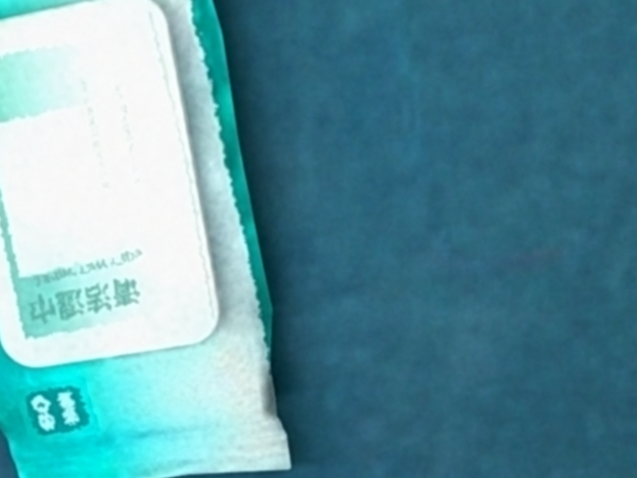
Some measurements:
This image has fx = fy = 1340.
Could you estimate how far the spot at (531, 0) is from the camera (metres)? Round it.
0.43 m.
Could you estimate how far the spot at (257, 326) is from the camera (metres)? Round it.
0.44 m.
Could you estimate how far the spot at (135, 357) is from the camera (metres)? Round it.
0.42 m.
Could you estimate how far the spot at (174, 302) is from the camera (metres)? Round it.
0.41 m.
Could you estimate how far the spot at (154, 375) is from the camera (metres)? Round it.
0.43 m.
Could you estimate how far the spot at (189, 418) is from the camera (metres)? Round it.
0.44 m.
